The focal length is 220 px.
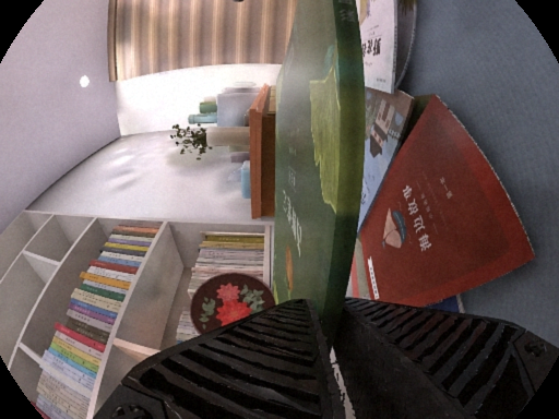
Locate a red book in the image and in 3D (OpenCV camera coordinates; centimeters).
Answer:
(444, 229), at (13.8, 1.7, 14.5)

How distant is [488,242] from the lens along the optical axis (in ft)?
0.332

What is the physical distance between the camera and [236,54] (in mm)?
1488

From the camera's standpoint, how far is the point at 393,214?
0.733 ft

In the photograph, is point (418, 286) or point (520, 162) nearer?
point (520, 162)

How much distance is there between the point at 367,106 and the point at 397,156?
0.474ft

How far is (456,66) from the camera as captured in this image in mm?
122

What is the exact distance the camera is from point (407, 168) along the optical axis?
0.199m

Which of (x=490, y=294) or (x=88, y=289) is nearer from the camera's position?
(x=490, y=294)

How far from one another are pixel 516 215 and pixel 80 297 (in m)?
0.885

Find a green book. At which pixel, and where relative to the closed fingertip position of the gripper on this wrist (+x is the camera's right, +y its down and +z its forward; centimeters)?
[335, 153], offset (-0.3, -4.2, -2.9)

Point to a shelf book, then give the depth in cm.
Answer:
[114,297], 46.6 cm

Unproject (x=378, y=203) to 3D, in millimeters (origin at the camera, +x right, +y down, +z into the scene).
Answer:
(129, -8, 264)

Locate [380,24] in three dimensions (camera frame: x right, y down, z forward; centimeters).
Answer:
(13.6, -24.9, 19.5)

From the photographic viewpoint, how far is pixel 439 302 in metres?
0.153

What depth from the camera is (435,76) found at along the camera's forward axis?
0.517 feet

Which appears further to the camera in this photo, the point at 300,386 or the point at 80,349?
the point at 80,349

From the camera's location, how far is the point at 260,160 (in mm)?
665

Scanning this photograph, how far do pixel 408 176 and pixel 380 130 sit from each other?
103mm

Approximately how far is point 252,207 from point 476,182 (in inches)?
27.59
